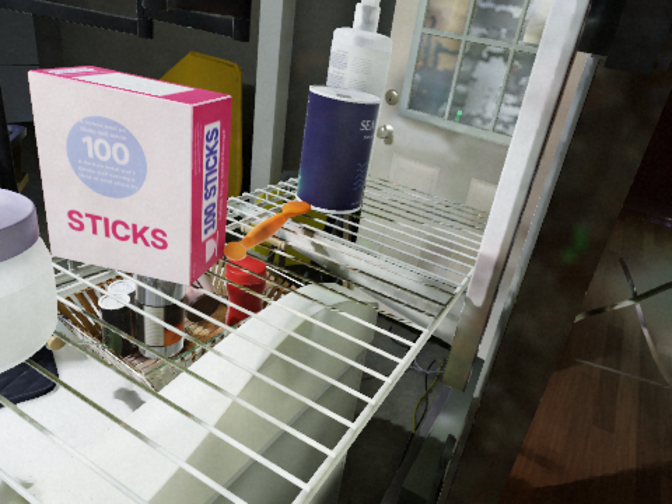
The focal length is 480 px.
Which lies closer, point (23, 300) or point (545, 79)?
point (23, 300)

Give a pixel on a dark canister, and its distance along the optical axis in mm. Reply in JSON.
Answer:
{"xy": [325, 139], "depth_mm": 547}

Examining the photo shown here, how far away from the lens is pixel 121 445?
0.523 metres

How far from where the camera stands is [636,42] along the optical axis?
0.607 m

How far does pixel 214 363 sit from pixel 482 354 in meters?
1.703

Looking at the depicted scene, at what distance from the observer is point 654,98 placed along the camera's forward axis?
0.794m

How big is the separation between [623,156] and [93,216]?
0.869 m

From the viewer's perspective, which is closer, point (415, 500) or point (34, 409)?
point (34, 409)

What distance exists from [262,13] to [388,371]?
1.657 m

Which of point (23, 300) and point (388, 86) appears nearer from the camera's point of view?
point (23, 300)

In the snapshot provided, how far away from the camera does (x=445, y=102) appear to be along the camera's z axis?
72.00 inches

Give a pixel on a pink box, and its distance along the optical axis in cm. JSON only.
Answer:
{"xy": [163, 221], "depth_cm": 37.4}

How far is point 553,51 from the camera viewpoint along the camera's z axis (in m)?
0.360

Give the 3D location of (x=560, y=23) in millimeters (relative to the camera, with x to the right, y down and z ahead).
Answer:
(172, -175, 351)

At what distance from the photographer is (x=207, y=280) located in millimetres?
845

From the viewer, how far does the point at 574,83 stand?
1544 millimetres

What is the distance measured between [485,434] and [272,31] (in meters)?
1.732

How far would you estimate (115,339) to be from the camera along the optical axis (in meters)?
0.734

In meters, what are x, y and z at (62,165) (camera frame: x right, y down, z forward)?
(-0.203, -0.064, 0.370)
